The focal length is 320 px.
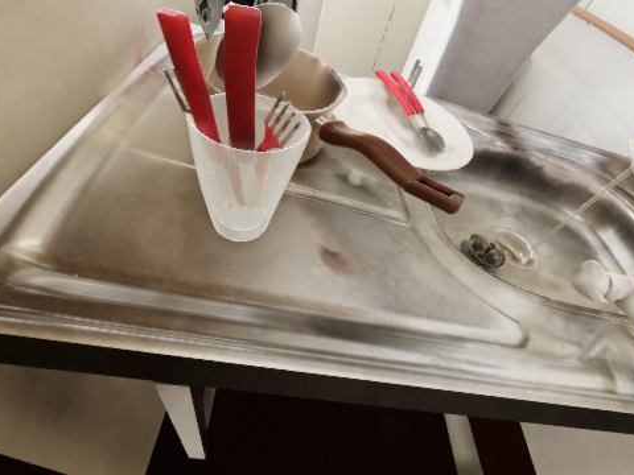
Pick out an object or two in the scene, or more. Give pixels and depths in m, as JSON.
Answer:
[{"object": "red handled utensil", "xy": [239, 120], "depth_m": 0.199}, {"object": "red handled spoon", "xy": [435, 144], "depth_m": 0.485}, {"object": "red handled knife", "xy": [200, 103], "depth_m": 0.205}]

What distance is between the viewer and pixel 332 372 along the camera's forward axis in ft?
0.684

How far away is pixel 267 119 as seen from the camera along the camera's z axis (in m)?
0.224

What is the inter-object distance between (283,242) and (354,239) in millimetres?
77

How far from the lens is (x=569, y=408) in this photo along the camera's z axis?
0.955ft

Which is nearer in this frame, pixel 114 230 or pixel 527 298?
pixel 114 230

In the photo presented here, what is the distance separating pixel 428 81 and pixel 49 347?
2.417ft

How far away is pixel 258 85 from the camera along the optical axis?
0.646ft

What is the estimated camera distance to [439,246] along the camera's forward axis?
1.223 feet

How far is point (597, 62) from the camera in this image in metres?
1.159

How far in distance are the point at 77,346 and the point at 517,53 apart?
764 mm

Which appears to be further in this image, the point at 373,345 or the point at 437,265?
the point at 437,265

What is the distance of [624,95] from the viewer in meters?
1.036

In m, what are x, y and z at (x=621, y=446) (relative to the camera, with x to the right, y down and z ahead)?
(0.850, 0.582, 0.859)

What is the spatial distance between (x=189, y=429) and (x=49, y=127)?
322 millimetres

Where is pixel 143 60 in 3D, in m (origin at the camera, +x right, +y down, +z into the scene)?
(-0.230, -0.238, 0.445)

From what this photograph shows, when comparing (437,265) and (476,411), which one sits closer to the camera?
(476,411)

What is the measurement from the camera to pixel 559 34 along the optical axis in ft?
4.512
